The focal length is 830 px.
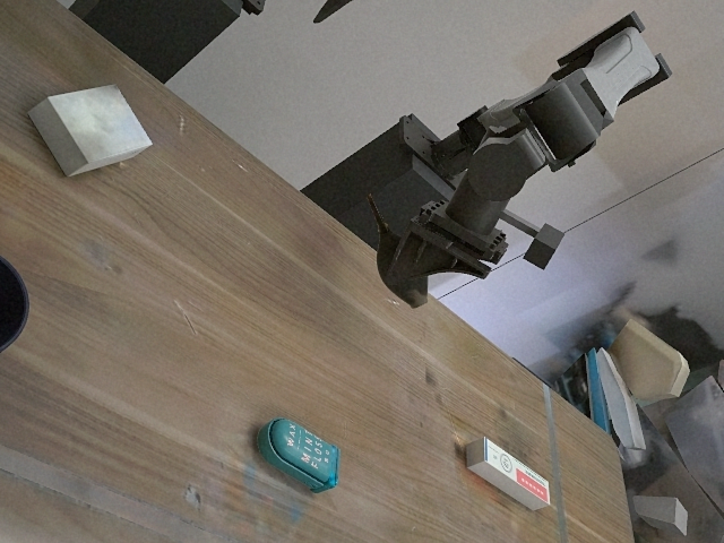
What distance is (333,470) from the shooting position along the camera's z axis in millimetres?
816

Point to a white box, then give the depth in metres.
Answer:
(109, 139), 0.775 metres

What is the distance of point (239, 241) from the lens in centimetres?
90.8

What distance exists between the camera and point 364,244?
3.612 feet

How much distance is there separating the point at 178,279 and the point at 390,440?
31.7 cm

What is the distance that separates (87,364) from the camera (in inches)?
27.12

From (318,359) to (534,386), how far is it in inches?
19.57

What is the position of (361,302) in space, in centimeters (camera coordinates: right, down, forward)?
(-0.1, 3.9, 103.5)

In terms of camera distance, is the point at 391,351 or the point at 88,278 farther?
the point at 391,351

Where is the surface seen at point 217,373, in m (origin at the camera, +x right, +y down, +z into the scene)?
(-0.138, 0.098, 0.796)

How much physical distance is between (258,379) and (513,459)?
0.416m

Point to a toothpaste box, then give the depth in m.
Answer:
(497,473), 1.055 m

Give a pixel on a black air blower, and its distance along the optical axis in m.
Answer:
(385,260), 0.934 m

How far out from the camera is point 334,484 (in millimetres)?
809

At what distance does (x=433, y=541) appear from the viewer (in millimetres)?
934

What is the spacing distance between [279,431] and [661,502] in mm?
1468

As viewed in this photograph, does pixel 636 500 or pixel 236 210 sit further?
pixel 636 500

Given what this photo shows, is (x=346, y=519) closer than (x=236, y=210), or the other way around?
(x=346, y=519)

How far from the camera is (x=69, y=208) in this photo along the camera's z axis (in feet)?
2.453

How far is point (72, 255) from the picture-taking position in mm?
727

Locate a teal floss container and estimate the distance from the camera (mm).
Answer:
(274, 442), 779 mm
